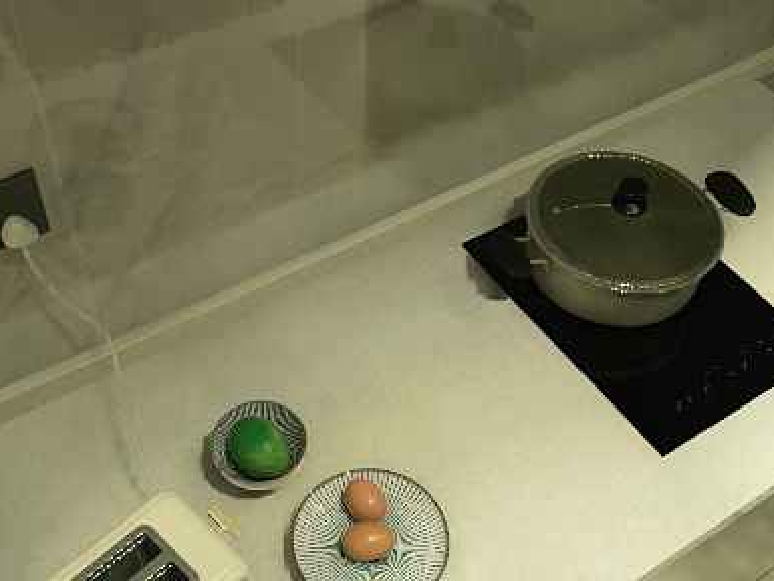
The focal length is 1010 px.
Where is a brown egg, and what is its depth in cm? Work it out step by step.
Pixel: (371, 547)
Opposite edges: (344, 552), (390, 529)
Span in pixels = sqrt((390 - 344)**2 + (552 - 529)**2) = 51 px
Physical span ~ 5.7 cm
Depth = focal length * physical span / span in pixels = 1010 * 5.7 / 51 = 112.9 cm
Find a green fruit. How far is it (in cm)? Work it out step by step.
Pixel: (254, 456)
Opposite edges: (241, 466), (277, 429)
Span in pixels = sqrt((277 - 241)**2 + (466 - 429)**2) = 52 px
Physical span ~ 5.9 cm
Depth = focal length * physical span / span in pixels = 1010 * 5.9 / 52 = 114.6 cm
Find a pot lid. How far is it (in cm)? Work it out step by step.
Pixel: (662, 226)
Opposite edges: (532, 220), (719, 220)
Span in pixels = 719 - 532 = 187 px
Physical span ~ 26.0 cm
Depth = focal length * physical span / span in pixels = 1010 * 26.0 / 187 = 140.4 cm
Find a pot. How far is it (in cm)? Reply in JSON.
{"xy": [639, 309], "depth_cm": 135.8}
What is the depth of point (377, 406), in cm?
130.4
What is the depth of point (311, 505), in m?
1.182
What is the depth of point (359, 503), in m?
1.156
